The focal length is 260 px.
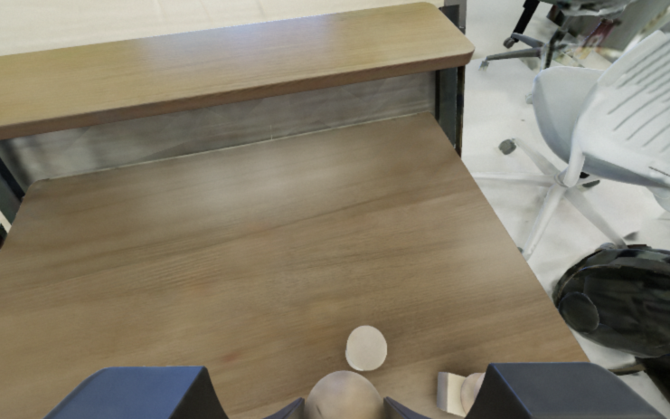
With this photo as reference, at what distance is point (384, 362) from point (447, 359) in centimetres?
6.3

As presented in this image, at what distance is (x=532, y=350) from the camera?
268 millimetres

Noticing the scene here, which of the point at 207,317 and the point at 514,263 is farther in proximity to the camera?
the point at 514,263

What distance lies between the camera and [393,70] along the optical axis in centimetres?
30.9

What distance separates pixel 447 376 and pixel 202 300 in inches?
10.30

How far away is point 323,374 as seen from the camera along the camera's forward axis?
0.26 m

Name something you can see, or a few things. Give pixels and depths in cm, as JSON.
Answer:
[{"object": "wooden cylinder", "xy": [365, 357], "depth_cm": 19.0}, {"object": "wooden arch block", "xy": [450, 395], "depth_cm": 22.7}]

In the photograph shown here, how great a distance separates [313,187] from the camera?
378 mm

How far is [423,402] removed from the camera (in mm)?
249

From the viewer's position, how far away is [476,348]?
0.27 metres

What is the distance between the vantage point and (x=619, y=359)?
865 millimetres

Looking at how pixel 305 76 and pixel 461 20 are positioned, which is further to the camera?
pixel 461 20

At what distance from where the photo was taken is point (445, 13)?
378 mm

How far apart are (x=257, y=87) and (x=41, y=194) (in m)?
0.36

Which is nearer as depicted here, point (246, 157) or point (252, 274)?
point (252, 274)

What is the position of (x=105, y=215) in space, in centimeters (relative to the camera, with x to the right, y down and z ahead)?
(-31.1, 0.8, 36.1)

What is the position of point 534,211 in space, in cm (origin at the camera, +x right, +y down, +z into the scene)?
(88.2, 0.7, 115.8)

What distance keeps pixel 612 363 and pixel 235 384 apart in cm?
121.7
